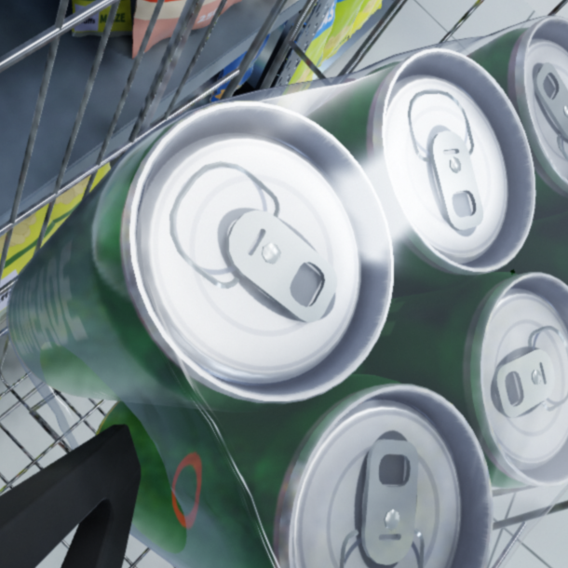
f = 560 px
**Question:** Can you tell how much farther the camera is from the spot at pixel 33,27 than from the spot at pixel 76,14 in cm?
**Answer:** Around 35.6 cm deeper.

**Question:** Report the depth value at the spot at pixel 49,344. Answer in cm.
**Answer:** The depth is 14.3 cm.

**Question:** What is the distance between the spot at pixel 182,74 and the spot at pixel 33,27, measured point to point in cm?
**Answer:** My estimate is 14.4 cm.

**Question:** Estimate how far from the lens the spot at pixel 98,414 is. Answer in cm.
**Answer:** About 92.3 cm from the camera.

